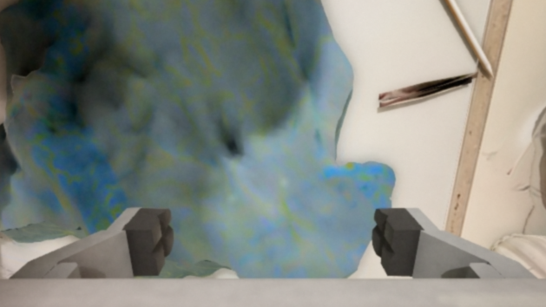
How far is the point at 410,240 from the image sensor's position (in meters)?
0.096

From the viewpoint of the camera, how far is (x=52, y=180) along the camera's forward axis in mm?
246

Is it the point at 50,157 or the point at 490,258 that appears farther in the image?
the point at 50,157

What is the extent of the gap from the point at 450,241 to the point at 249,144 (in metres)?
0.181

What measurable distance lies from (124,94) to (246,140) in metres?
0.108

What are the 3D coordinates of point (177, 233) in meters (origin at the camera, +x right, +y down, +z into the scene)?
(-0.083, 0.070, 0.261)

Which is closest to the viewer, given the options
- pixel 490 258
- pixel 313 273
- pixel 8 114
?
pixel 490 258

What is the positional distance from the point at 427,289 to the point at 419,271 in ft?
0.142

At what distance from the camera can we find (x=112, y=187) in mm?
247

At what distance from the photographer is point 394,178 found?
286 millimetres

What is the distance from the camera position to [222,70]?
9.84 inches

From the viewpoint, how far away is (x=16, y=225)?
273 millimetres

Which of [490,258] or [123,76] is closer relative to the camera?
[490,258]

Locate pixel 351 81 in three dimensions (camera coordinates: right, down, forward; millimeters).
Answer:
(66, -60, 251)

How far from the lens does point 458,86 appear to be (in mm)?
263

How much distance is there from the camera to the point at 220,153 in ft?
0.840

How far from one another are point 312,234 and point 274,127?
11.1cm

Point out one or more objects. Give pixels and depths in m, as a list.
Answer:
- wooden stick (474, 46): 0.251 m
- tweezers (432, 87): 0.265 m
